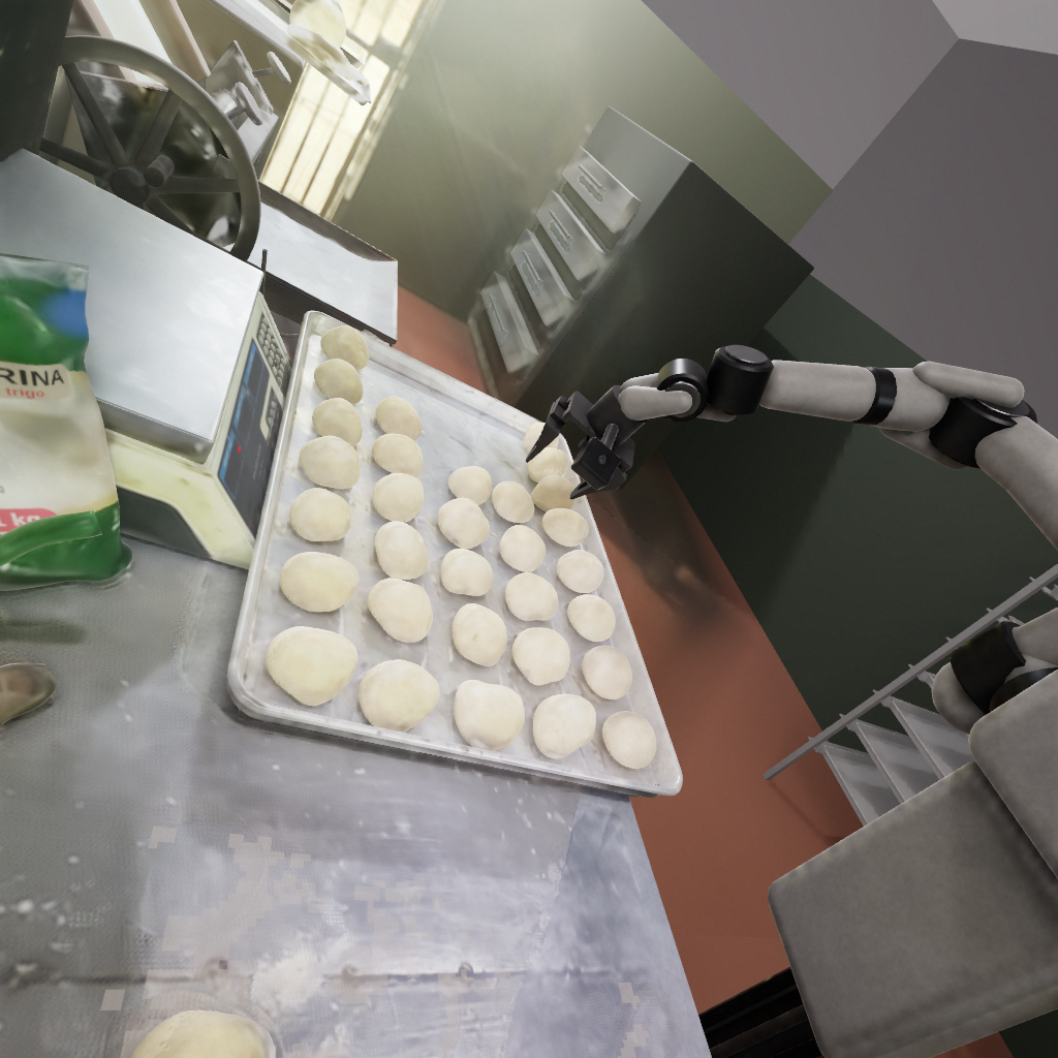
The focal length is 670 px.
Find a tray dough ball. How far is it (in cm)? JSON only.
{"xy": [318, 466], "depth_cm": 71.7}
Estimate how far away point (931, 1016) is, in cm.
56.1
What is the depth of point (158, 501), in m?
0.549
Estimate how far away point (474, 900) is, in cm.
52.4
